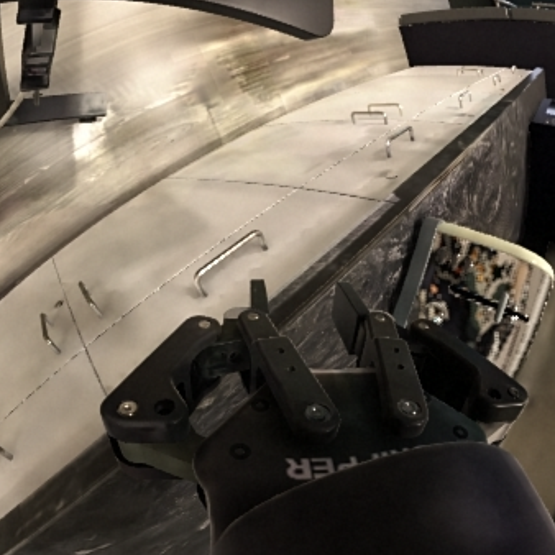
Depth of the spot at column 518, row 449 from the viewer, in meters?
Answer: 0.580 meters
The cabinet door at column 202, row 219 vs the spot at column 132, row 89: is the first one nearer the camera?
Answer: yes
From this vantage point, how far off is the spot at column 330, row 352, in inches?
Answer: 13.1 inches
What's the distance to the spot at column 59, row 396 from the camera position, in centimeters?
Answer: 30.6 centimeters
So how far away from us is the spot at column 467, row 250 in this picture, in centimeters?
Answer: 33.0 centimeters
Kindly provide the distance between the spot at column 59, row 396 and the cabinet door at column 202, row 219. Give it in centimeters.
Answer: 36.4 centimeters
